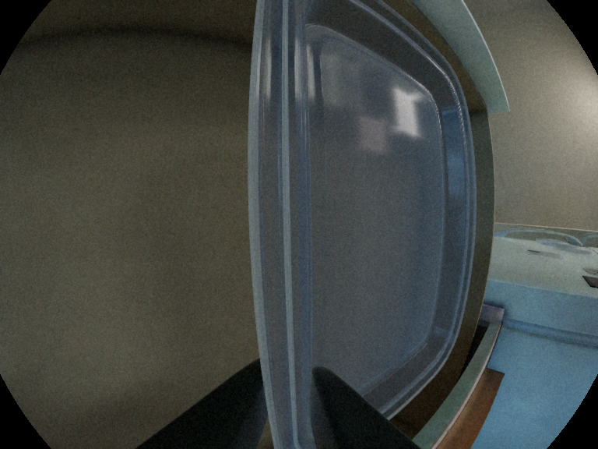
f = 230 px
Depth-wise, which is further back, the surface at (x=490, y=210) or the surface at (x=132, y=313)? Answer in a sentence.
Looking at the surface at (x=490, y=210) and the surface at (x=132, y=313), the one further back is the surface at (x=490, y=210).
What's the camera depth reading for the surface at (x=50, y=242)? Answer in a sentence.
Judging by eye, the surface at (x=50, y=242) is 0.072 meters from the camera.
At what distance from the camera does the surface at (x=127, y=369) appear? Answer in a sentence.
Measured from the camera, the surface at (x=127, y=369) is 0.098 meters away.
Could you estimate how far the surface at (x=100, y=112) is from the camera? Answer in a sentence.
Seen from the camera, the surface at (x=100, y=112) lies at a depth of 0.083 meters.
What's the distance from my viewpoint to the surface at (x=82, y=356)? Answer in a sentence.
The distance between the lens and the surface at (x=82, y=356) is 0.080 meters.
